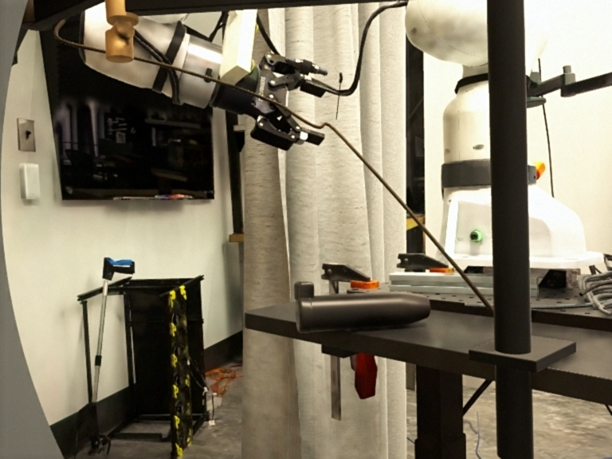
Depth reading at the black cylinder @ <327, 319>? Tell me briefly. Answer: It's roughly 61 cm from the lens.
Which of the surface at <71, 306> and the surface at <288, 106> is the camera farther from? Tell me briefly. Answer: The surface at <71, 306>, it's more distant.
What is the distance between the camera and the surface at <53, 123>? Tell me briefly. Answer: Estimated at 208 cm.
